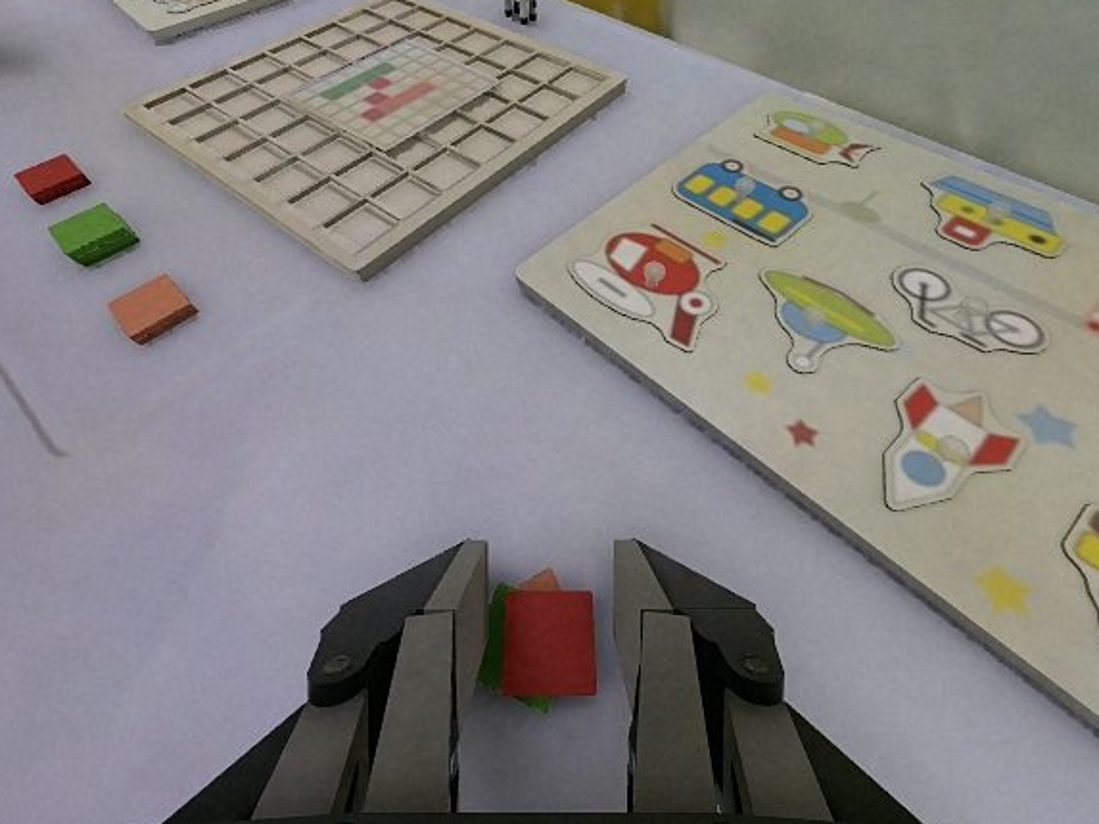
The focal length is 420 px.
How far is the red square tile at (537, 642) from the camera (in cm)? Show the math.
Real size ≈ 2.6 cm
Opposite edges: (502, 642), (594, 642)
Size in the image = 594 - 502 = 92 px
Distance from the camera = focal length · real size / size in the image = 420 · 2.6 / 92 = 11.9 cm
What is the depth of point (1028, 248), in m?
0.190
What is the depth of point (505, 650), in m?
0.116
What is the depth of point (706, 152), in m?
0.226
